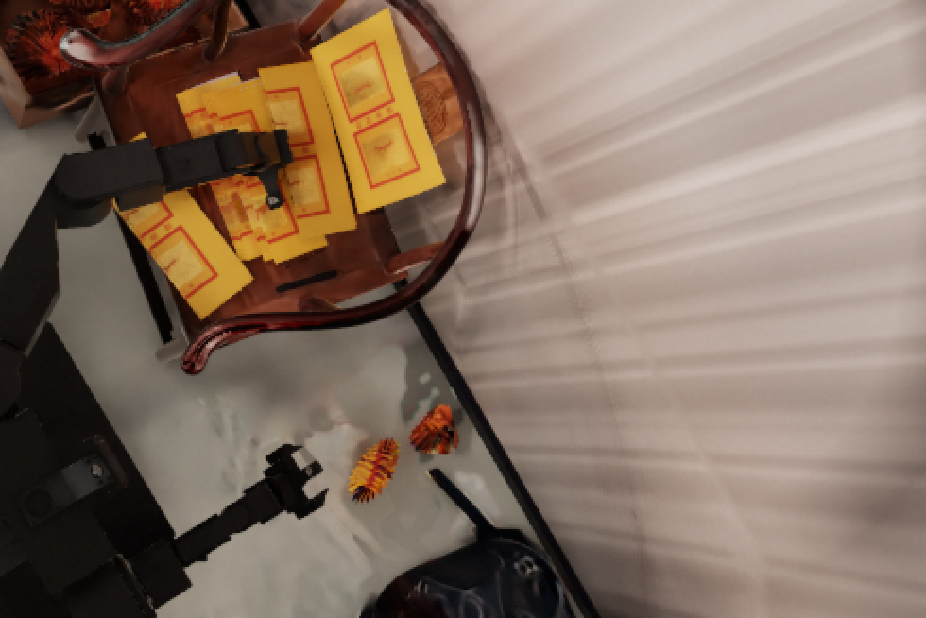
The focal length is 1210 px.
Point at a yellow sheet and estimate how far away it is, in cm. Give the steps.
Location: (307, 184)
Edge pixels: (289, 68), (329, 234)
Apparent size = sqrt((329 - 289)**2 + (234 - 68)**2) = 171 px
Physical size ~ 33.4 cm
Depth = focal length * physical size / apparent size = 1210 * 33.4 / 171 = 236.3 cm
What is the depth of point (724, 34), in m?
1.529
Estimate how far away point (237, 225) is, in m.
2.271
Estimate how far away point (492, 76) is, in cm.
205.2
